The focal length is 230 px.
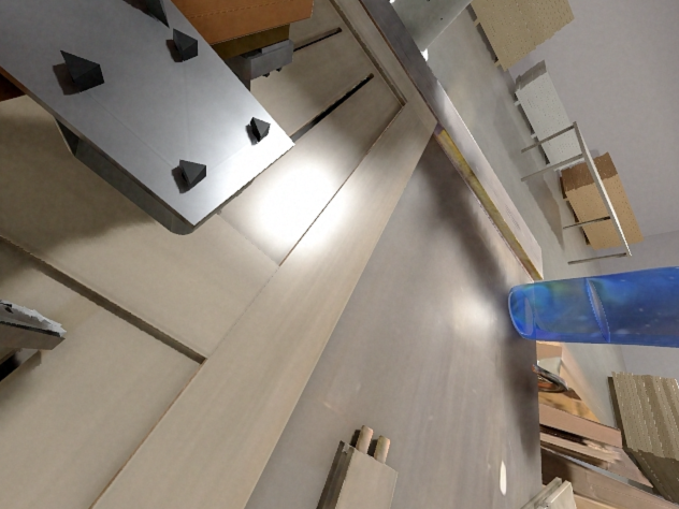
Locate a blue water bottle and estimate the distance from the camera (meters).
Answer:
[658, 300], 0.261 meters

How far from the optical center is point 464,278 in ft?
1.052

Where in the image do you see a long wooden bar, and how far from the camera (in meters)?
(370, 478), 0.150 meters

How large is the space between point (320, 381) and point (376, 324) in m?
0.068

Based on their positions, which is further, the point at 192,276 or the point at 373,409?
the point at 373,409

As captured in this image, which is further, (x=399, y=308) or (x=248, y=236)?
(x=399, y=308)

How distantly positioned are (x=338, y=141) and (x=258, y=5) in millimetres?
162

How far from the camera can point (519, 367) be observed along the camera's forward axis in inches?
14.00

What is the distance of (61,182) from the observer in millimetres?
99

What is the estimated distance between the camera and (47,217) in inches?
3.70

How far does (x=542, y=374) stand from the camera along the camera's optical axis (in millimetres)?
370

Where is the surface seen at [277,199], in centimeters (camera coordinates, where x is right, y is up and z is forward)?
(-4.4, 3.9, 16.4)

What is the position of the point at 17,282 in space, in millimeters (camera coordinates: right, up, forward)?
(-123, -11, 89)

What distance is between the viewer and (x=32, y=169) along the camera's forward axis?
0.095 meters

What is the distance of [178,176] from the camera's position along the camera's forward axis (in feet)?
0.112

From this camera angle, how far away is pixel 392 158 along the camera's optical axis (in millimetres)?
256

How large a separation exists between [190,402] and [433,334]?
0.731 feet

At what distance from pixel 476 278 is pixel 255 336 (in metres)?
0.329

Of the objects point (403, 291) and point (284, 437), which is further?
point (403, 291)
